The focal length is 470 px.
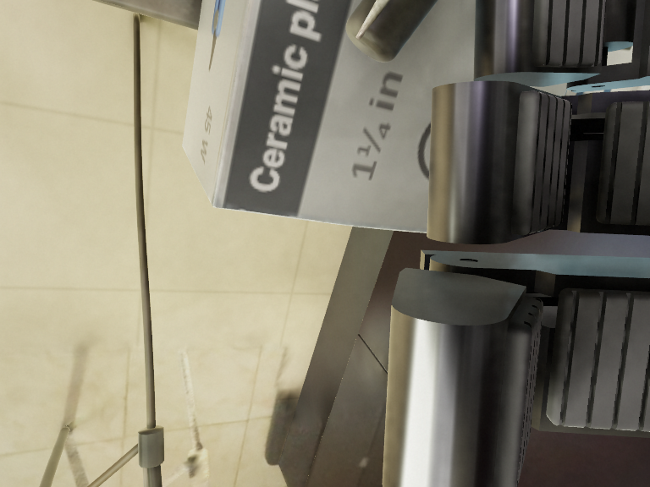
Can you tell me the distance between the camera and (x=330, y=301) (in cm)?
113.9

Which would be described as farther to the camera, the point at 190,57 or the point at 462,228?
the point at 190,57

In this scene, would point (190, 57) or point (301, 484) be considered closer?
point (190, 57)

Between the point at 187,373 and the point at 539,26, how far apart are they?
1109 millimetres

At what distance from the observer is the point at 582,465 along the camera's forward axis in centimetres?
55.2

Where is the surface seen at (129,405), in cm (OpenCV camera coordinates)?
(-44.3, 36.6, 105.6)

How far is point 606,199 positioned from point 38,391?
3.682 feet

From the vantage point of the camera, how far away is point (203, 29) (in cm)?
14.2

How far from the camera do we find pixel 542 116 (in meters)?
0.067

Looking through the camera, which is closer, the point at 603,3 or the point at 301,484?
the point at 603,3

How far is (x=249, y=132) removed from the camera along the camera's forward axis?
0.116 m

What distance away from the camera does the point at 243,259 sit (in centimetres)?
99.9

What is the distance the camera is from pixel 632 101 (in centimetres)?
7.8

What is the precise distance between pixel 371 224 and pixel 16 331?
962 mm

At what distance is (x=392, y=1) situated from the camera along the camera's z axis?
0.287ft

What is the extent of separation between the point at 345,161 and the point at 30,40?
766mm

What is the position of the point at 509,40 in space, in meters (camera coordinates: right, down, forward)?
(0.034, -0.038, 0.087)

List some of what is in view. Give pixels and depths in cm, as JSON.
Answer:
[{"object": "tripod", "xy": [150, 453], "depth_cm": 51.6}]
